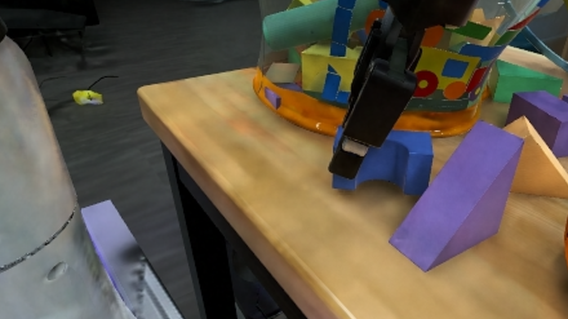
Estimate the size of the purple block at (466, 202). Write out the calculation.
Actual size ~ 10.3 cm
Opposite edges: (419, 267), (517, 135)
Size in the image = sqrt((517 - 419)**2 + (267 - 135)**2) = 164 px
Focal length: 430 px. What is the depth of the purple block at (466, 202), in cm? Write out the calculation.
Distance = focal length * actual size / size in the image = 430 * 10.3 / 164 = 27.0 cm
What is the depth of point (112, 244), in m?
0.409
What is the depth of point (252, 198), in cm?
33.6
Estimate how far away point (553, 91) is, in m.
0.504
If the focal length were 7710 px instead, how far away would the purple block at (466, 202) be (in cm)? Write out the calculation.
Distance = focal length * actual size / size in the image = 7710 * 10.3 / 164 = 484.2 cm
